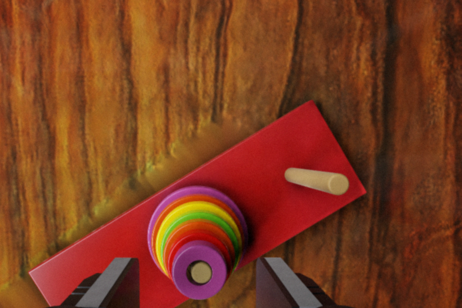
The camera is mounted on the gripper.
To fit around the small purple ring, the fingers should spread 2.0 centimeters.
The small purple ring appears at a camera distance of 12.5 centimeters.
